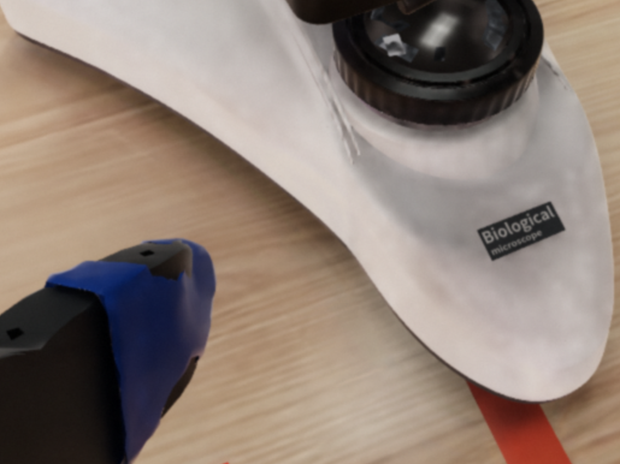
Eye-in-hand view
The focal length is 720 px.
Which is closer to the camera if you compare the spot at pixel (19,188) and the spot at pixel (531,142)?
The spot at pixel (531,142).
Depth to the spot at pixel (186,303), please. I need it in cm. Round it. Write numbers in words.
Eleven centimetres.
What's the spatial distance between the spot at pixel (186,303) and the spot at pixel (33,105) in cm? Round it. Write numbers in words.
Twenty-five centimetres.
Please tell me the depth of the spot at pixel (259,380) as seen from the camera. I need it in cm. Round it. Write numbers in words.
Twenty-five centimetres.
